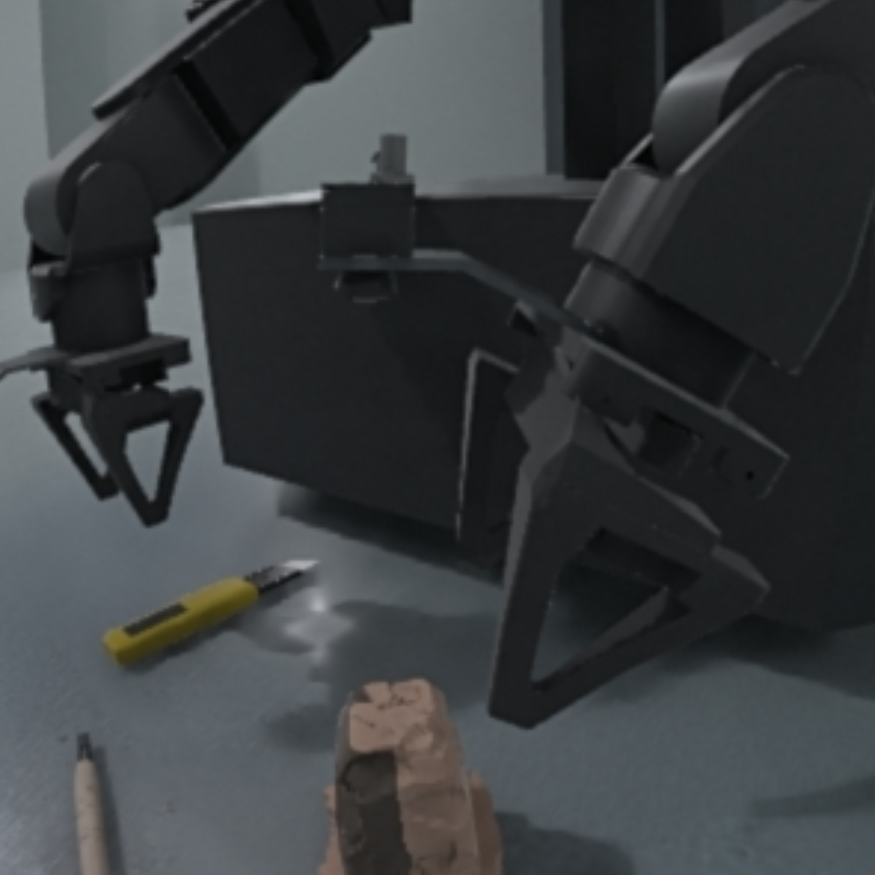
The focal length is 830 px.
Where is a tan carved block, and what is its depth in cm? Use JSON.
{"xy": [440, 852], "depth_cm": 29.4}
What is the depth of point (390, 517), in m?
0.659
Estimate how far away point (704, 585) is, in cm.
19.7
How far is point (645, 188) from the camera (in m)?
0.205
